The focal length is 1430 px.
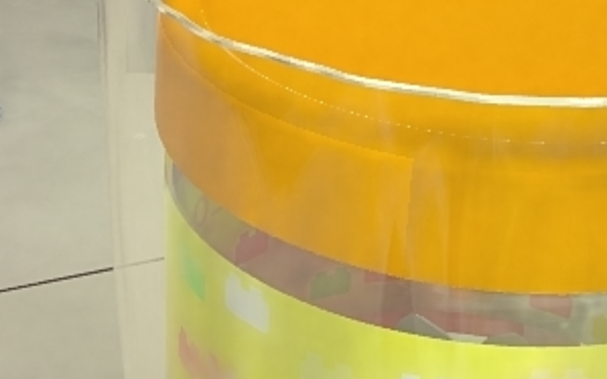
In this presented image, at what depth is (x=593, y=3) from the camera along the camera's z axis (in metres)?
0.298

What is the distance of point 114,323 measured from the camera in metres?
0.541

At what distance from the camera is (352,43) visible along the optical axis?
0.274 metres

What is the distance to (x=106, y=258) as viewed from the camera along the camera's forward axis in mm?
580

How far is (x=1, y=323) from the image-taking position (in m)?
0.539

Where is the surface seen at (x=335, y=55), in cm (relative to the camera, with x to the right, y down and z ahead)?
(0.6, -2.5, 26.9)

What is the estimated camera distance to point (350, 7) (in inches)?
11.43

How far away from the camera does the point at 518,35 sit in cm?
28.1

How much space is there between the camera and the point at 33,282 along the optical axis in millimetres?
563

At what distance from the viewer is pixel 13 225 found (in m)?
0.599
